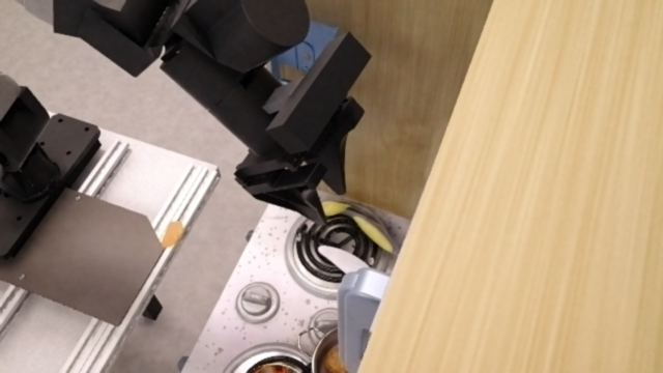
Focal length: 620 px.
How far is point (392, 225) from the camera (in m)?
0.818
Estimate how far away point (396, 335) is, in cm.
27.5
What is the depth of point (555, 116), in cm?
33.9
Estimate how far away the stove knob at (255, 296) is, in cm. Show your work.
Actual size ~ 3.7 cm
Opposite edges: (255, 285), (255, 316)
Apparent size = 316 - 285 = 31 px
Depth = focal length * actual size / apparent size = 620 * 3.7 / 31 = 74.0 cm
